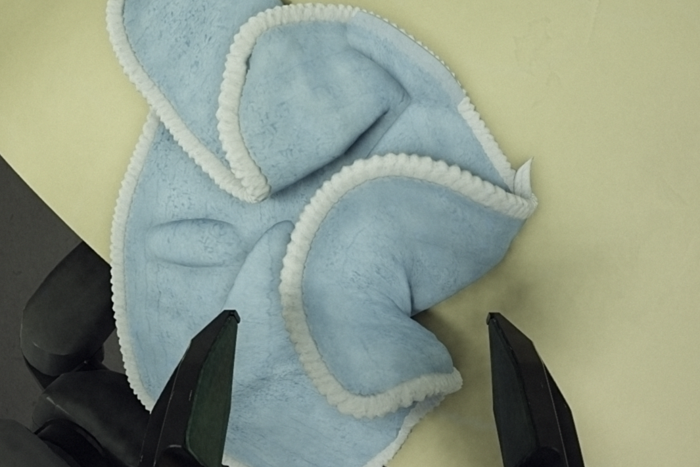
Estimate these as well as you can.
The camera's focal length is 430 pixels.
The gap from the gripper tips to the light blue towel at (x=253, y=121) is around 9cm.
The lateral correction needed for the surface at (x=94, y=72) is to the left.
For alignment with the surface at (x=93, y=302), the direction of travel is left.
